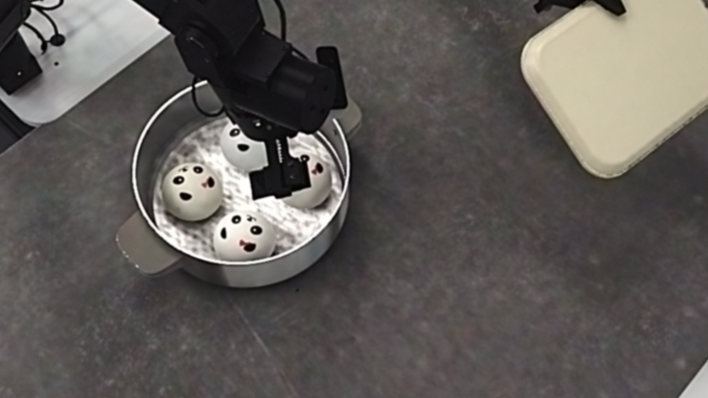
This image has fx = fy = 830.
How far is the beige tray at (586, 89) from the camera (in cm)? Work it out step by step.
Actual span ≈ 17.0 cm
Opposite edges: (586, 0), (676, 131)
Apparent span = √((676 − 586)² + (131 − 0)²) = 159 px
Depth = focal length × actual span / apparent span = 830 × 17.0 / 159 = 88.7 cm
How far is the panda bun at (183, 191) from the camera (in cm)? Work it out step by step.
Actual span ≈ 6.9 cm
Opposite edges: (161, 191), (223, 191)
Apparent span = 223 − 161 = 62 px
Depth = focal length × actual span / apparent span = 830 × 6.9 / 62 = 92.4 cm
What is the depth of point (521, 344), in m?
0.950
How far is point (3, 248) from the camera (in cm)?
95.6
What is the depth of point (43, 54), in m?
1.056
